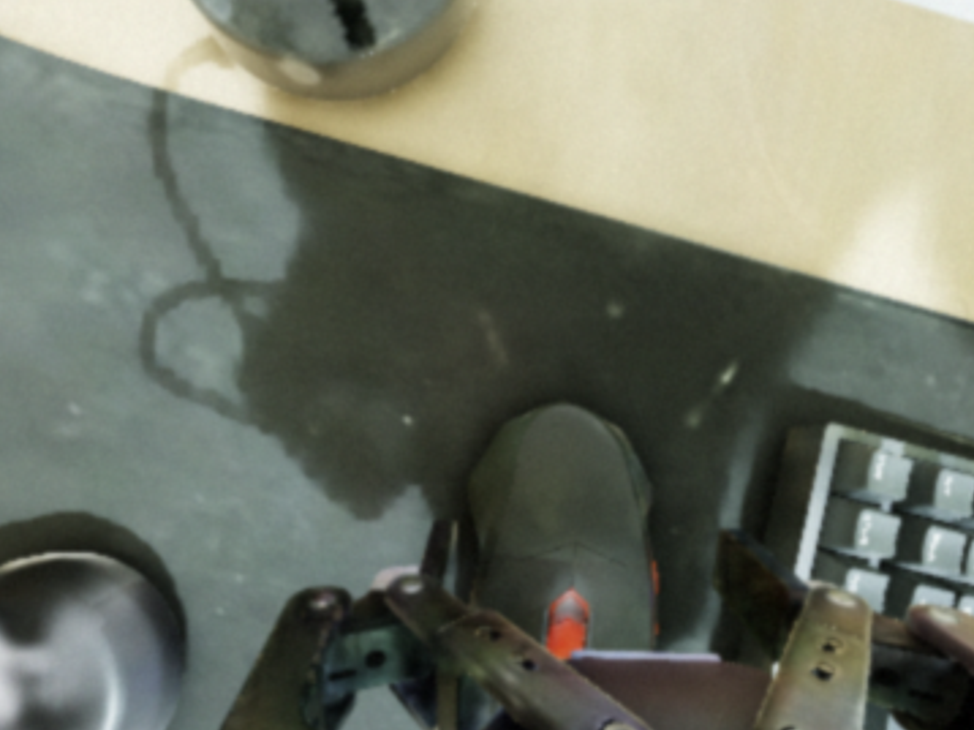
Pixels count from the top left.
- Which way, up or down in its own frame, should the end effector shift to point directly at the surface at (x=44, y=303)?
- Move up.
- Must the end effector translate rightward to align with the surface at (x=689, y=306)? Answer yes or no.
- yes
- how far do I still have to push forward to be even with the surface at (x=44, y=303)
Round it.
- About 3 cm.
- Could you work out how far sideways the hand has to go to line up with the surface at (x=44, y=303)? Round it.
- Probably 21 cm to the left.
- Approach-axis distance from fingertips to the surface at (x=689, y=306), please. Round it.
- It's 4 cm.
